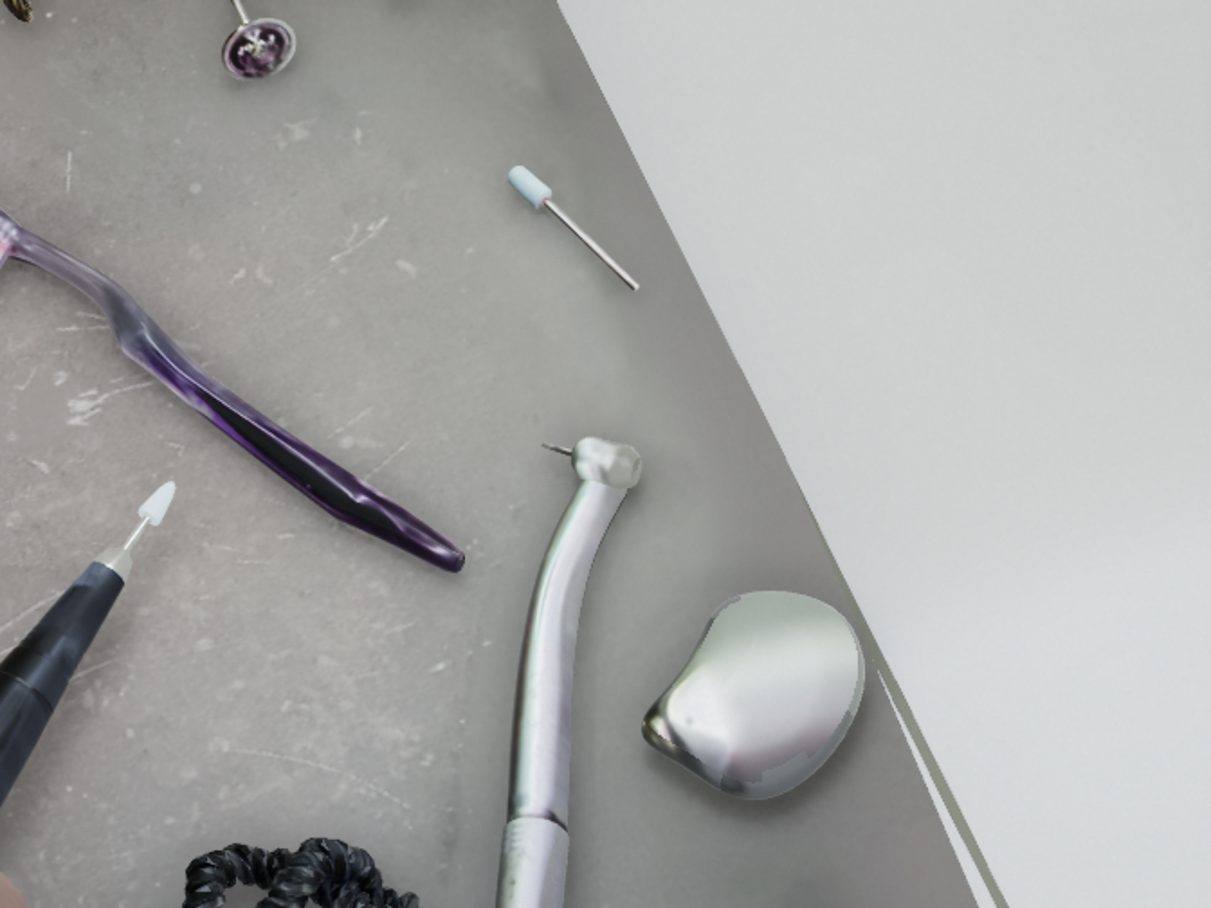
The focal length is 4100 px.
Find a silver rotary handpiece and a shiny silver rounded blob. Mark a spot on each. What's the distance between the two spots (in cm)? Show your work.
Silver rotary handpiece: at (557, 595), depth ≈ 105.9 cm
Shiny silver rounded blob: at (786, 690), depth ≈ 103.2 cm
Difference in the image plane ≈ 6.2 cm
Depth difference = 105.9 − 103.2 = 2.7 cm
Straight-line distance = √(difference in the image plane² + depth difference²) = √(6.2² + 2.7²) = 6.8 cm
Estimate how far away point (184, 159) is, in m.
1.13
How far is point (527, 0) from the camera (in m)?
1.15
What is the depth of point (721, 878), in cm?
103.6
